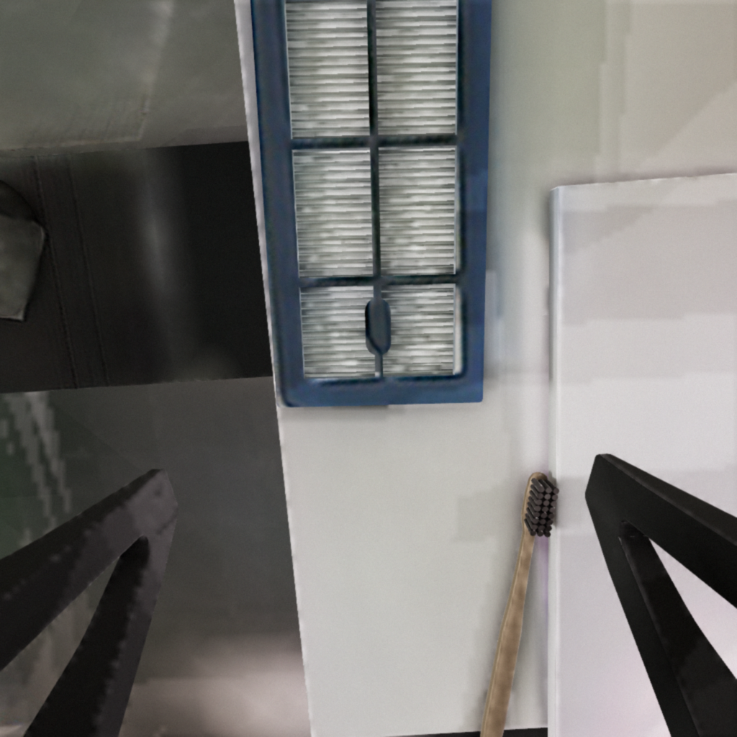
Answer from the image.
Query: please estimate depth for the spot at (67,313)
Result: ~52.8 cm.
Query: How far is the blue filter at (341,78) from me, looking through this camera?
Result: ~17.5 cm.
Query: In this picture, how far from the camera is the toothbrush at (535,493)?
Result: ~20.7 cm.
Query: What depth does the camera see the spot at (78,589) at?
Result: ~7.6 cm.
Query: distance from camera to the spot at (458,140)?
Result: ~17.5 cm.
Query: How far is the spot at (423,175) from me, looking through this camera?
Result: ~18.1 cm.
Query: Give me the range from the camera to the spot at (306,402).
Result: ~19.4 cm.
